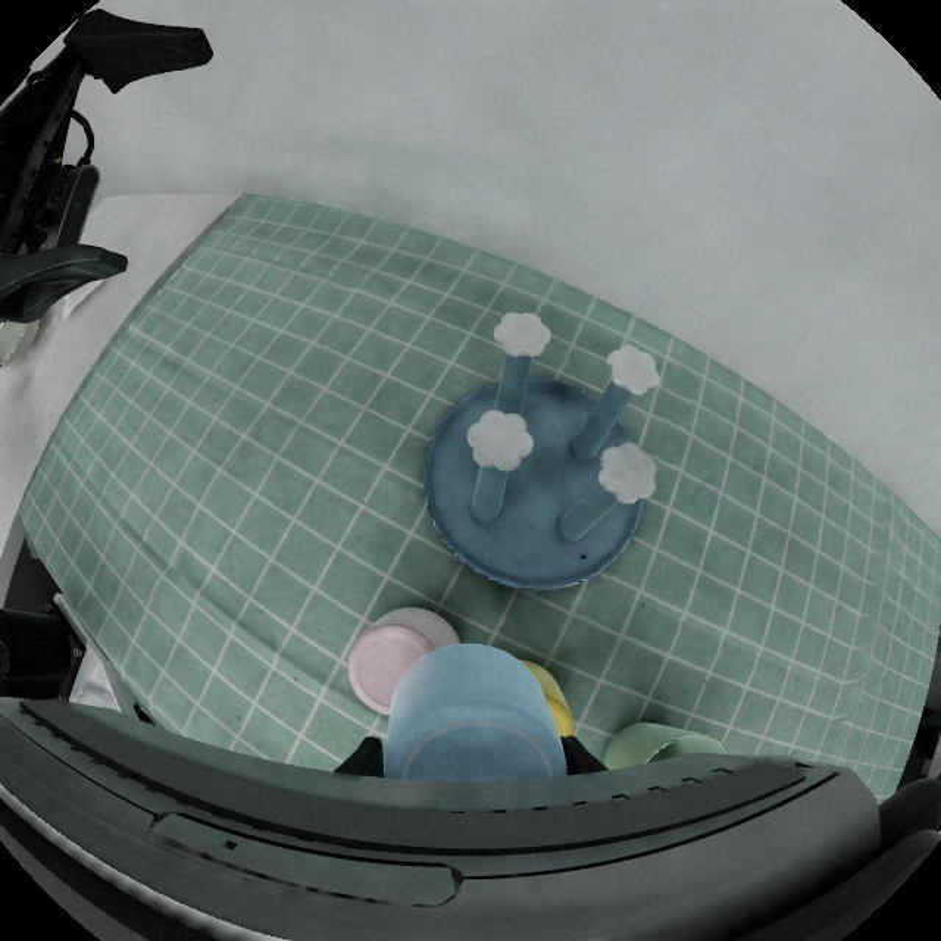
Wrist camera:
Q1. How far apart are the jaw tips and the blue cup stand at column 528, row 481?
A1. 9.2 inches

